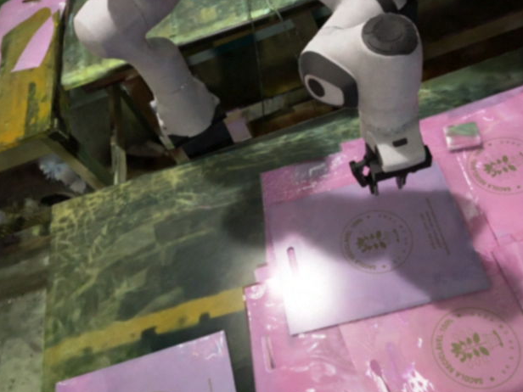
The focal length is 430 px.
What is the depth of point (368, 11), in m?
0.604
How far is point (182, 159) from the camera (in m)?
1.933
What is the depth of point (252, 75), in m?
2.417
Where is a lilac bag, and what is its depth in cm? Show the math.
Pixel: (375, 263)
Endpoints: (277, 268), (463, 224)
Size in the image = √((463 − 277)² + (268 − 224)²) = 191 px
Actual size ≈ 41.0 cm
Depth = focal length × actual size ÷ size in the image = 430 × 41.0 ÷ 191 = 92.3 cm
